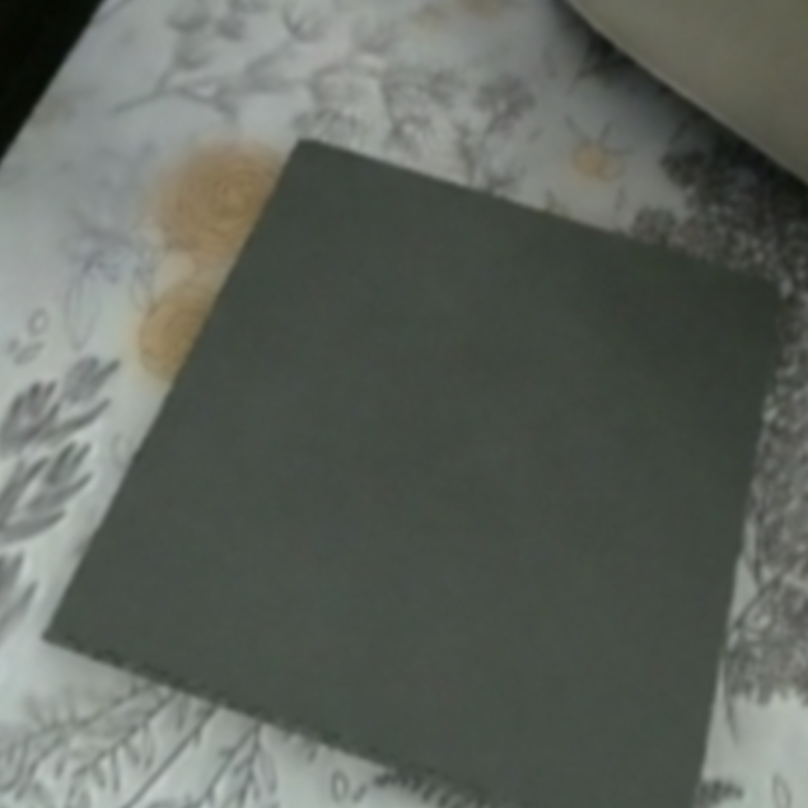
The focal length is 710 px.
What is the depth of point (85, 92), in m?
0.210
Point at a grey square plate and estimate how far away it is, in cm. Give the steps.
Pixel: (438, 438)
Opposite edges: (174, 375), (734, 582)
Size in pixels = sqrt((734 - 174)**2 + (582 - 375)**2) = 597 px
Physical size ~ 12.6 cm
Distance from the camera = focal length * physical size / size in pixels = 710 * 12.6 / 597 = 15.0 cm
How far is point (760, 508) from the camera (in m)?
0.175
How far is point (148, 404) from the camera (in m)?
0.177
